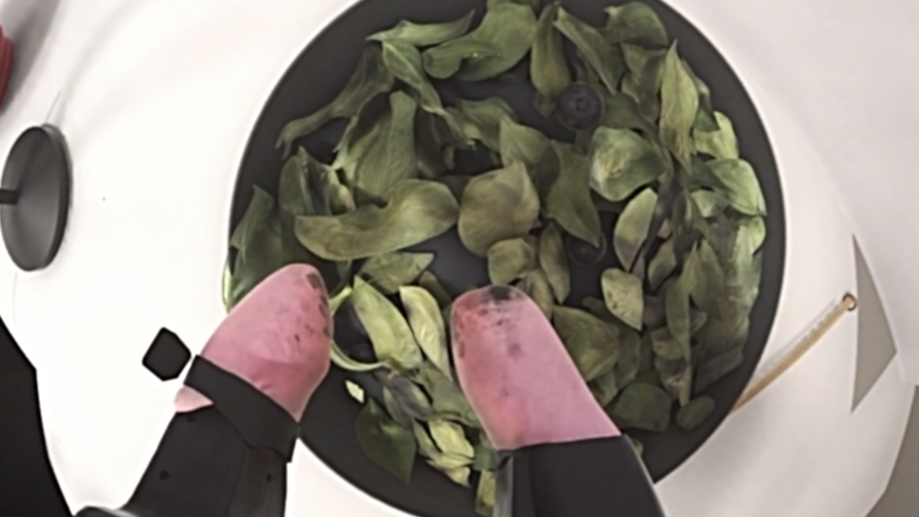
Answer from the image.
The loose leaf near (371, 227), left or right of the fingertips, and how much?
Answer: left by 1.6 centimeters
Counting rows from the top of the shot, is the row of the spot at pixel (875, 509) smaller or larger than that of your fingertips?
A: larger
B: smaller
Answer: A
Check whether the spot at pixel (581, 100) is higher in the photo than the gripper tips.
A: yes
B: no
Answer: A
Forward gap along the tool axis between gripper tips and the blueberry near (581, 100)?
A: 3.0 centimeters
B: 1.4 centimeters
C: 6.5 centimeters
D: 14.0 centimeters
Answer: C
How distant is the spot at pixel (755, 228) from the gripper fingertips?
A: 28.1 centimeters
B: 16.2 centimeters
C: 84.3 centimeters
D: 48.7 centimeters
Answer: B
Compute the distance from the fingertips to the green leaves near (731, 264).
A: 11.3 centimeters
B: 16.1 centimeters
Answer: B
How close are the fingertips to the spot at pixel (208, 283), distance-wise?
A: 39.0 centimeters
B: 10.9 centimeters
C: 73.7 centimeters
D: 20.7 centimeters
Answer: B
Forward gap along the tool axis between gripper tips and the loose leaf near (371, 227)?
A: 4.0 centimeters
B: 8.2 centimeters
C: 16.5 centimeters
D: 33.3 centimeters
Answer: A
